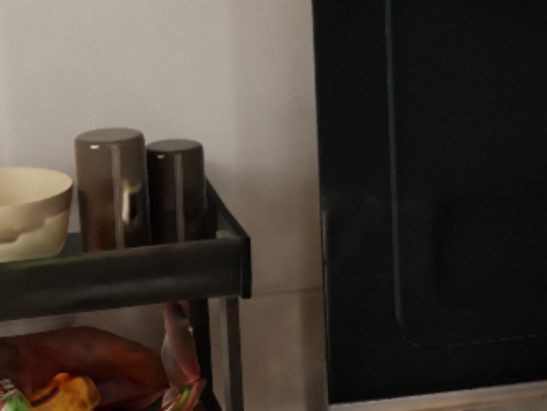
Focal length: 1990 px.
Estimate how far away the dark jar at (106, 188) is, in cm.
130.8
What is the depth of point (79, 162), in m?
1.298
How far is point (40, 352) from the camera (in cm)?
135.3
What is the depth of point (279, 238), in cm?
144.8
